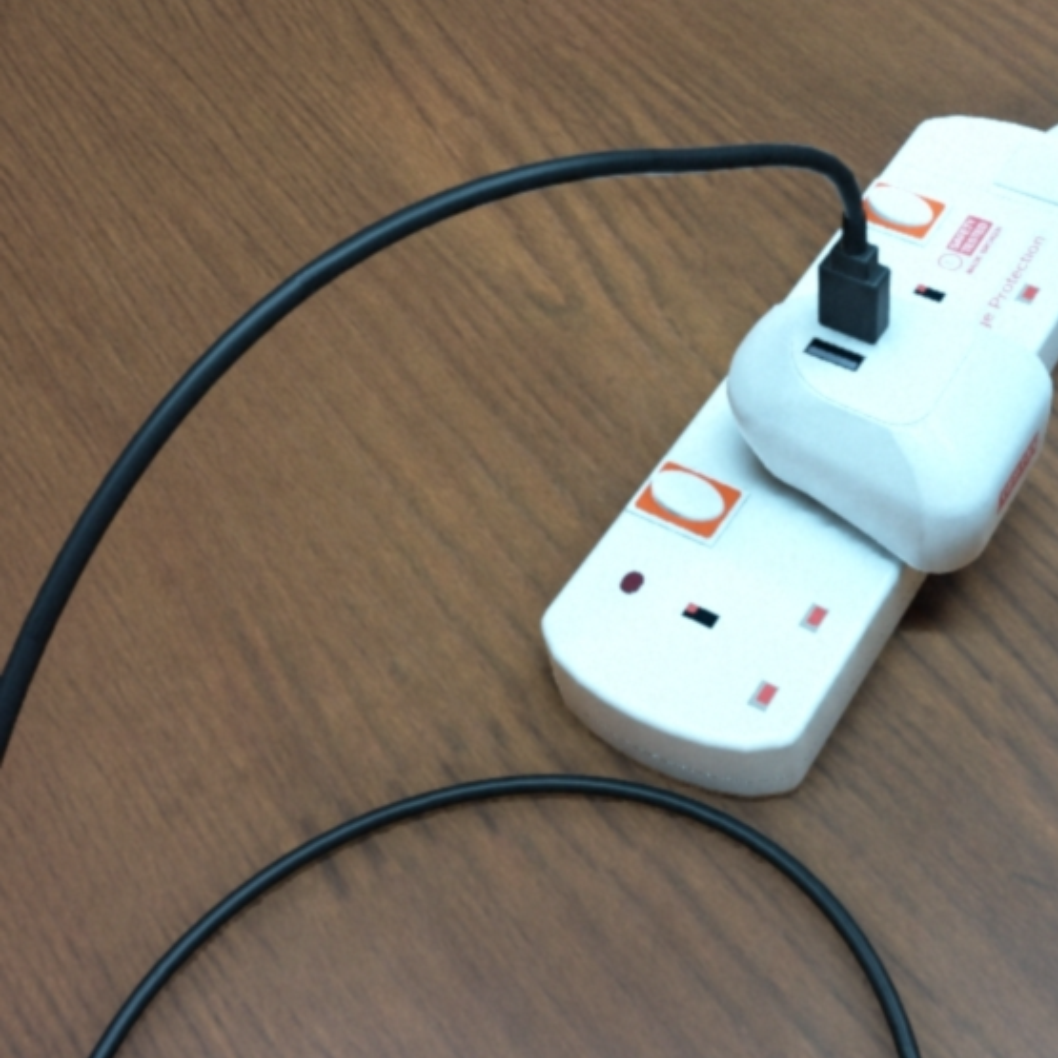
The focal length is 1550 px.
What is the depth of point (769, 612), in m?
0.327
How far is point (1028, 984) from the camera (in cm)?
30.1
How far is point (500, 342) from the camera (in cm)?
41.2
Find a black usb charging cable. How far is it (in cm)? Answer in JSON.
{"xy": [624, 159], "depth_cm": 25.0}
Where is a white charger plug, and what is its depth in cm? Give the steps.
Pixel: (875, 418)
Endpoints: (754, 327), (1019, 487)
Apparent size = √((1019 − 754)² + (487 − 327)²) = 310 px
Real size ≈ 6.6 cm
Distance from the camera = focal length × real size ÷ apparent size = 1550 × 6.6 ÷ 310 = 33.0 cm
